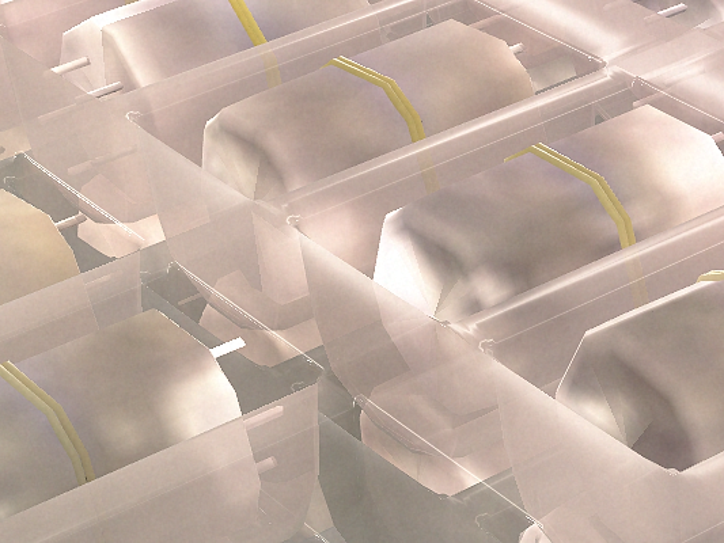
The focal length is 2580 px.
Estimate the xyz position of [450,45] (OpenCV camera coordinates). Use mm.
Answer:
(17, -42, 483)

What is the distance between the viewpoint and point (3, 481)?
375 mm

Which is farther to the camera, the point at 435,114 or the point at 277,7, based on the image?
the point at 277,7

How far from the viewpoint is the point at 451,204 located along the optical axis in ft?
1.406

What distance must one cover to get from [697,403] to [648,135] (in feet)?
0.260

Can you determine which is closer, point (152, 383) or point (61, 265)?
point (152, 383)

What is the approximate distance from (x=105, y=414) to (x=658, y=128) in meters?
0.118

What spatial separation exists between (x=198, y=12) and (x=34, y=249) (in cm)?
9.0

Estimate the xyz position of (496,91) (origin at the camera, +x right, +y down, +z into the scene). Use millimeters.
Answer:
(25, -33, 476)

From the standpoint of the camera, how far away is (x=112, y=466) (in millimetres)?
383

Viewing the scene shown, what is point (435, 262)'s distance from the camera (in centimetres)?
42.6

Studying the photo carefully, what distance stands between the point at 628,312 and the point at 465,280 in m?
0.033

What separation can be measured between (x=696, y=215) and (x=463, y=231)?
0.143 feet

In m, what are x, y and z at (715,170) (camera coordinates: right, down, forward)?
(0.060, -0.017, 0.440)

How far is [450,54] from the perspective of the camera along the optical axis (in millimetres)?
479

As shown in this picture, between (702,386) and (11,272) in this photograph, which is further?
(11,272)

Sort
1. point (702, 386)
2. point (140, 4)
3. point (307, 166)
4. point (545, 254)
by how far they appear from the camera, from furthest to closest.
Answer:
point (140, 4) → point (307, 166) → point (545, 254) → point (702, 386)

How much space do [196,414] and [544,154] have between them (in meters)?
0.086

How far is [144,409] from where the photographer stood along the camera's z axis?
0.387 m

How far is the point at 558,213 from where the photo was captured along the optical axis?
0.426 meters

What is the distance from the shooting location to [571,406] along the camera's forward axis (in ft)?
1.321

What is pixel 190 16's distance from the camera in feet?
1.655

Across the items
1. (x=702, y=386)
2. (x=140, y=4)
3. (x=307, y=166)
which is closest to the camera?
(x=702, y=386)
